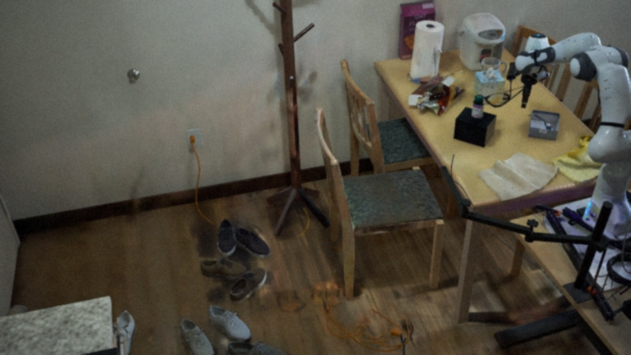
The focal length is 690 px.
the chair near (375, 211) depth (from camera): 3.27 m
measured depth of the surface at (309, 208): 3.88 m
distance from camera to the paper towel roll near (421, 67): 3.58 m
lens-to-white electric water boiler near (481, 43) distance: 3.58 m
